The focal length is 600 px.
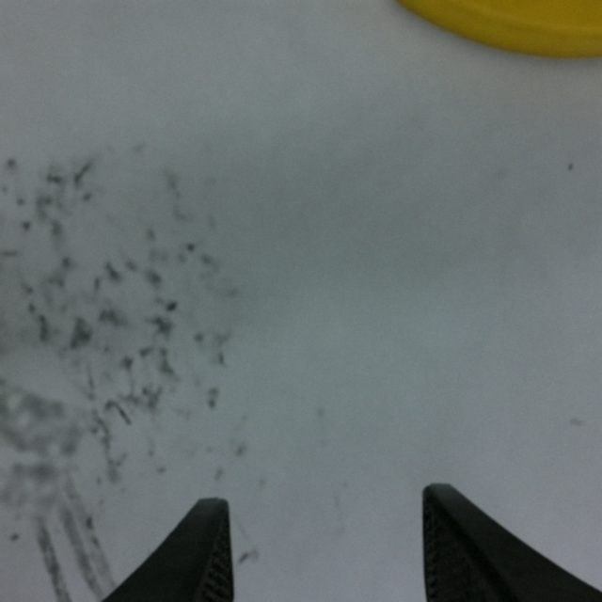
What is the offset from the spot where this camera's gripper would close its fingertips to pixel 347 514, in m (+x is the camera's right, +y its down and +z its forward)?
(0.010, 0.027, 0.083)

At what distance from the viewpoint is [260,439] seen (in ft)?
0.651

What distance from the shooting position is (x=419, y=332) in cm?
20.7

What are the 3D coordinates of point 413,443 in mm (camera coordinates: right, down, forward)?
(38, 48, 201)

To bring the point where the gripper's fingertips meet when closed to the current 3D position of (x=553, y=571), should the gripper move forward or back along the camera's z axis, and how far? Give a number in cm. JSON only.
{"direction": "back", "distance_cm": 3.6}

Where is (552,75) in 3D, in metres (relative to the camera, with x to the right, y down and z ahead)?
(0.094, -0.085, 0.224)

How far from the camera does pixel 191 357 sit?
0.201 meters

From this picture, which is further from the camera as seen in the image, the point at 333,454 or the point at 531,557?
the point at 333,454

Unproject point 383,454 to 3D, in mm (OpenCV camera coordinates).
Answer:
(28, 52, 200)

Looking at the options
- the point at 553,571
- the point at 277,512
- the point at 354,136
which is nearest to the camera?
the point at 553,571

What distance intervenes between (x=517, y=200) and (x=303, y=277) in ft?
0.272

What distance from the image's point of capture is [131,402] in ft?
0.650

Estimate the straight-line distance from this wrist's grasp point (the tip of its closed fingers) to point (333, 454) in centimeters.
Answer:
8.6

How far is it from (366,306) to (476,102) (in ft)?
0.286

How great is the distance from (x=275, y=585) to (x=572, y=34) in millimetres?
213

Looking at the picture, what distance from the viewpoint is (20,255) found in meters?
0.203

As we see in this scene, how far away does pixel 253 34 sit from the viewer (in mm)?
219

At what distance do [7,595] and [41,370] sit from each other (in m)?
0.071

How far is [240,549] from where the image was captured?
0.634 ft

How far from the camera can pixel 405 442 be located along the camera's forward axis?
0.201 metres

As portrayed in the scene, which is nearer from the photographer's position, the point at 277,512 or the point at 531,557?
the point at 531,557

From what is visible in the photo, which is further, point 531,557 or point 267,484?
point 267,484

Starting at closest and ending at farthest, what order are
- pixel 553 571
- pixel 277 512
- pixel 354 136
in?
pixel 553 571, pixel 277 512, pixel 354 136

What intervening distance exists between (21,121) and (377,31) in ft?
0.437

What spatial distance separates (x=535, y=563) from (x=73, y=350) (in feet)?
0.531

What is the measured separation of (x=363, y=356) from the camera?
204mm

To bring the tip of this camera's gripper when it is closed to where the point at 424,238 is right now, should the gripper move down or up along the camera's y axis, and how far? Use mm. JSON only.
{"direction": "up", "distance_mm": 66}
